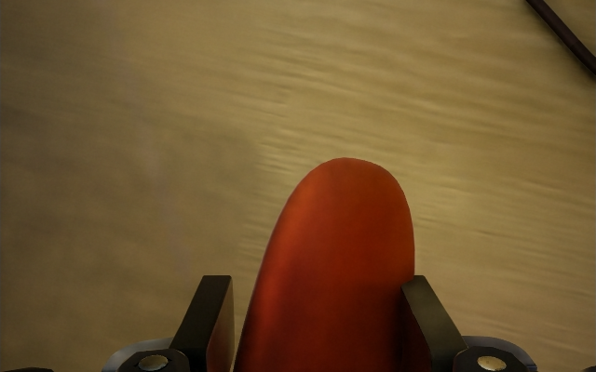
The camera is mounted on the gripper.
Q1. Before approaching the dark cable, how far must I move horizontally and vertically to be lined up?
A1. I'd say 11.4 centimetres to the right and 8.4 centimetres up.

Q2. How far forward of the tool tip is the dark cable, along the tool axis?
A2. The dark cable is 13.4 centimetres ahead.

